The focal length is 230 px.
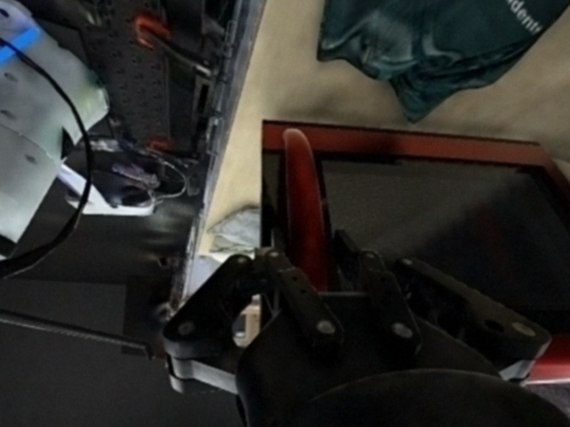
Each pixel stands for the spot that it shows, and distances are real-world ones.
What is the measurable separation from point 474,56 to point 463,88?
1.73 inches

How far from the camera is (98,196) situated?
16.39 inches

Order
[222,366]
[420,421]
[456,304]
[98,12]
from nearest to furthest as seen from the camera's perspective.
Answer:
[420,421]
[222,366]
[456,304]
[98,12]

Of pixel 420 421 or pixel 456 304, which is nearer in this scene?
pixel 420 421

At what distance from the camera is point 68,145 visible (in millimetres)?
269

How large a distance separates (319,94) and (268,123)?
0.07m

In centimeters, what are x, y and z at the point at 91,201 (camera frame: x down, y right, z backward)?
(-2.5, -40.6, -43.0)

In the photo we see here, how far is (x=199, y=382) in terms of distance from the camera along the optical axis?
0.08 meters

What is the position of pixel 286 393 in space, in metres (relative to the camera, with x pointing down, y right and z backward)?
(0.049, -0.001, -0.061)

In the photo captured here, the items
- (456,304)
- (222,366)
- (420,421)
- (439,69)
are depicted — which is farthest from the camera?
(439,69)

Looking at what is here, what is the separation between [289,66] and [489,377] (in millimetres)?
279

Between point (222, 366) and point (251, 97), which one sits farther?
point (251, 97)

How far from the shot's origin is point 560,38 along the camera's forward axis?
0.25m

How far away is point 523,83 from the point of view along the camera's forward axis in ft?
0.95

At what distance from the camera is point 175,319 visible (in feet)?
0.26

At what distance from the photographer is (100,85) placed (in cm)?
30.9

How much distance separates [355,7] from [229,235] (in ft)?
1.42

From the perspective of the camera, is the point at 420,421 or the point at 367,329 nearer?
the point at 420,421

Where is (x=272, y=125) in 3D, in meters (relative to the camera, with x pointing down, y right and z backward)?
(-0.104, -0.020, -0.267)

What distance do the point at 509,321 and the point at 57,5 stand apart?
0.50 metres

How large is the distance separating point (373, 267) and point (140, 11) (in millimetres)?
393

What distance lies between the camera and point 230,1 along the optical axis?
2.775 feet

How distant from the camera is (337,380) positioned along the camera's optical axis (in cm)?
6.6
